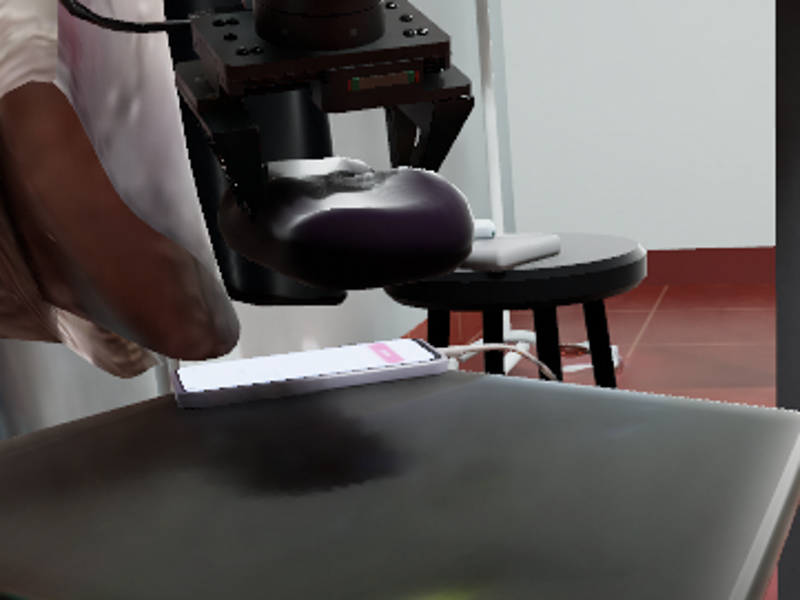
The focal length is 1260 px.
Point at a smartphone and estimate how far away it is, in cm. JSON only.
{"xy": [298, 375], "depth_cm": 75.0}
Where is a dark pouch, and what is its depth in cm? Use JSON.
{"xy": [422, 231], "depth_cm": 53.1}
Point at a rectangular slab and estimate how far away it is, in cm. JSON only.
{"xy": [526, 253], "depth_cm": 109.3}
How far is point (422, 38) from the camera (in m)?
0.558
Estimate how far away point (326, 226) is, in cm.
52.3
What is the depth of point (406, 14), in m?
0.577
